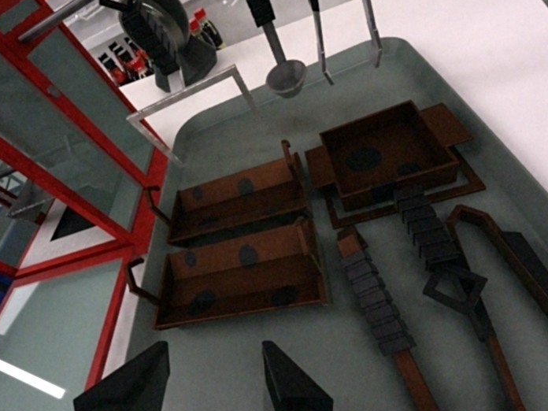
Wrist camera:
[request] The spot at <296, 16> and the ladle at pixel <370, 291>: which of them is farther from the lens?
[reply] The spot at <296, 16>.
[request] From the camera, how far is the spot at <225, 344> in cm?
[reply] 18.9 cm.
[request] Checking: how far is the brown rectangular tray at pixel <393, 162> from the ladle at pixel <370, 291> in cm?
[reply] 10.5 cm.
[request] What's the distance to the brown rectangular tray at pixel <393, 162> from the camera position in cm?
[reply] 22.3 cm.
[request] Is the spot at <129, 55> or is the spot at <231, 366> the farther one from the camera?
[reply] The spot at <129, 55>.
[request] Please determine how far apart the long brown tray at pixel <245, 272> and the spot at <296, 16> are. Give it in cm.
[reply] 90.3 cm.
